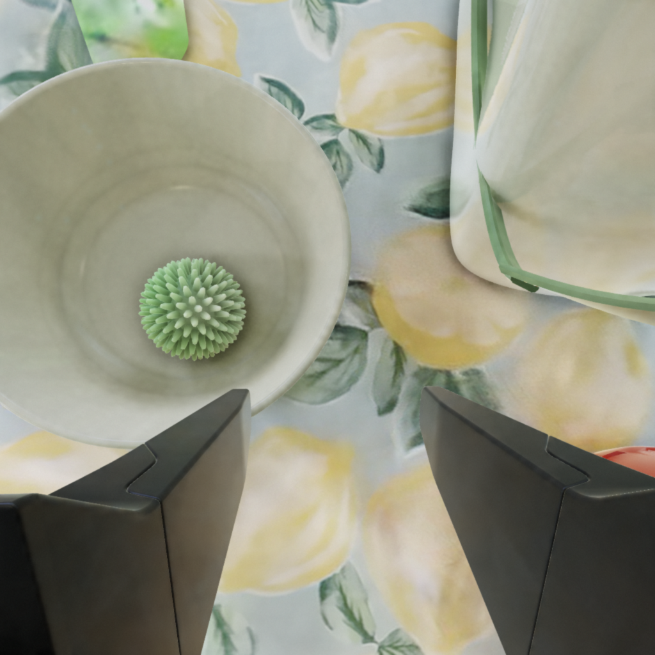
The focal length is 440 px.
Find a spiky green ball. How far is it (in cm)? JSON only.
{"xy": [173, 314], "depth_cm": 17.4}
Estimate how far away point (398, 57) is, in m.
0.249
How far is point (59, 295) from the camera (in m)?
0.202
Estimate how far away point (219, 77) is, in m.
0.170
